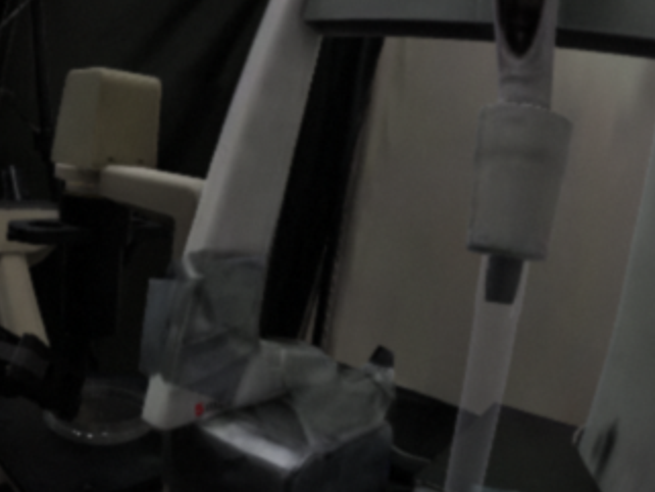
Input: is the surface at column 649, row 372 further away than 700 mm from cam
Output: no
Input: Depth reading at the surface at column 264, row 454 (mm)? Number only.
Output: 267
Input: What distance is the surface at column 211, row 360 from the camera at (mm)? Number only.
Output: 288
Input: What depth does the camera see the surface at column 3, row 252 at (mm)? Number only.
Output: 527
Input: Tell me the distance from the viewpoint to the surface at column 347, row 411. (in mm) Number only.
Output: 326
Input: At what distance from the camera does the surface at column 3, row 260 appear (mm)? Number only.
Output: 523
Input: Using depth, how far is the surface at column 211, row 360 from the surface at column 3, row 260 (mm)? Number only.
Output: 358
